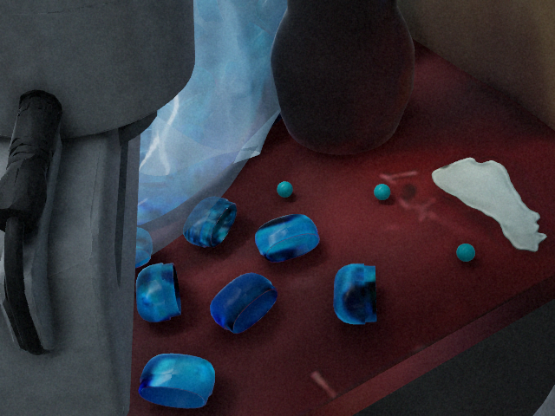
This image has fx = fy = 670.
Operator: What's the z-distance of the dark brown bottle at [339, 111] from the camera?
Robot: 42.0 centimeters
Operator: Give the depth of the blue cap at [359, 302] relative to the camera.
Robot: 34.5 centimeters
Operator: Is pixel [425, 26] nearer the camera than pixel [532, 216], or is it the reverse?
Robot: pixel [532, 216]
Operator: At what distance from the camera does pixel [39, 147] appear?
Robot: 16.9 centimeters
Operator: Is pixel [99, 28] located more distant from the camera compared to pixel [548, 38]? Answer yes or no.
Robot: no
Operator: I want to know how far pixel [482, 18] is from the camera.
Robot: 47.2 centimeters
